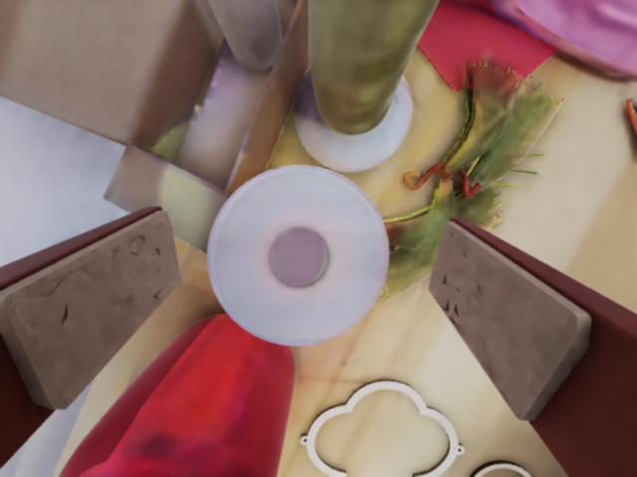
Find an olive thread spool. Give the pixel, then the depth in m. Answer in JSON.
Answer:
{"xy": [351, 107], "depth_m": 0.099}

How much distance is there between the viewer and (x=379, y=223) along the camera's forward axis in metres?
0.082

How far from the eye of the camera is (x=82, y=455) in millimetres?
71

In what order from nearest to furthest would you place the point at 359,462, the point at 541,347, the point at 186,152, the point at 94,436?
the point at 541,347, the point at 94,436, the point at 186,152, the point at 359,462

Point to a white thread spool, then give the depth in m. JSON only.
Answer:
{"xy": [262, 263], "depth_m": 0.083}

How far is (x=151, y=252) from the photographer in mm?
61

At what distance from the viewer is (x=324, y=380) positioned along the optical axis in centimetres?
15.7

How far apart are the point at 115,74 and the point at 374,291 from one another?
0.418 feet

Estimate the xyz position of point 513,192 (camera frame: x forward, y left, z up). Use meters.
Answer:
(0.148, -0.114, 0.027)

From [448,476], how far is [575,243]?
0.549 feet

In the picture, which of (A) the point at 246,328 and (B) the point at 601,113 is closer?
(A) the point at 246,328

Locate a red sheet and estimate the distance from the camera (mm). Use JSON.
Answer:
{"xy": [465, 23], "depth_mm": 137}

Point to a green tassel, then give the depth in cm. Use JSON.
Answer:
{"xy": [502, 134], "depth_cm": 13.9}

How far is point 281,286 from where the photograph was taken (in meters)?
0.085

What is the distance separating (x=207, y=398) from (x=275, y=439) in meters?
0.032

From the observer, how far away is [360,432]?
0.161 metres

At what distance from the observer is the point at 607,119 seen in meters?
0.145

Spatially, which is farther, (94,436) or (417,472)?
(417,472)

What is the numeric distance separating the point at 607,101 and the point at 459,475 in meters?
0.244

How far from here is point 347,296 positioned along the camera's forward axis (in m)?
0.085

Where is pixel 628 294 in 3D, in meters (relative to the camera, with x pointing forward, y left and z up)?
(0.155, -0.189, -0.034)
